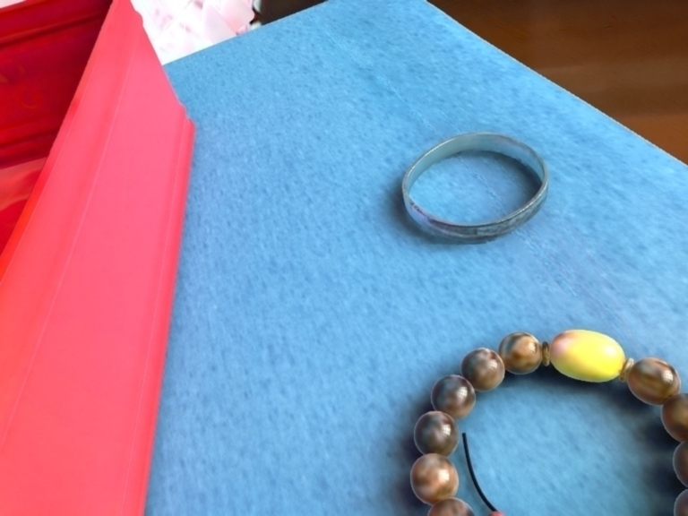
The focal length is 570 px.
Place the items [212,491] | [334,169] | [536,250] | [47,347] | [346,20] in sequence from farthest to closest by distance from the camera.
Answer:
1. [346,20]
2. [334,169]
3. [536,250]
4. [212,491]
5. [47,347]

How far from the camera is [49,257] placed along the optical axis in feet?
0.443

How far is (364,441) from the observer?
0.148 m

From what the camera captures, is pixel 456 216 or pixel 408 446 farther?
pixel 456 216

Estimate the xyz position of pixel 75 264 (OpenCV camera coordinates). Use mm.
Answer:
(-68, 2, 145)

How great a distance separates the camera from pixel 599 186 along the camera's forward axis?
0.194 meters

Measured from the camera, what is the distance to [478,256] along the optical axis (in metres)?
0.184

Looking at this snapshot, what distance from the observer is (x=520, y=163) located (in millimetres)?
212

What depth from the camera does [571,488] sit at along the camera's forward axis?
0.424 ft

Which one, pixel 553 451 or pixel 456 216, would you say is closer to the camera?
pixel 553 451

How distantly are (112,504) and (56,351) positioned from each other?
40 millimetres

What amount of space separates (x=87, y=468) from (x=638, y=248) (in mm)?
162

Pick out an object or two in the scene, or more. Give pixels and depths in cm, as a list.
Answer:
- brown large bead bracelet [654, 389]: 13.1 cm
- silver bangle [434, 224]: 19.0 cm

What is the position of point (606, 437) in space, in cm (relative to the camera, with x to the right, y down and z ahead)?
(6.2, 4.3, 13.5)

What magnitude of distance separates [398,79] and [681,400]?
7.68 inches

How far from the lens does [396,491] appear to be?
0.138 meters

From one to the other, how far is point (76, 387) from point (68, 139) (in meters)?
0.068

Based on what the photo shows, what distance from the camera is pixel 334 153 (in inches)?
9.53
